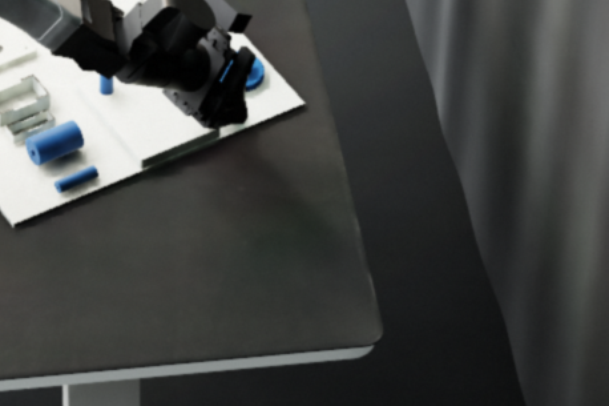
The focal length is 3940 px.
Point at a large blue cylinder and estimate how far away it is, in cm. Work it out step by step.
Pixel: (60, 136)
Edge pixels: (28, 154), (80, 132)
Size in the image = √((80 - 28)² + (154 - 132)²) = 56 px
True size ≈ 6.5 cm
Depth = focal length × true size / size in the image = 3940 × 6.5 / 56 = 457.3 cm
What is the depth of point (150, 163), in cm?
446.2
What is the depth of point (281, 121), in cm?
452.6
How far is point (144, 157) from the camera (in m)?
4.45
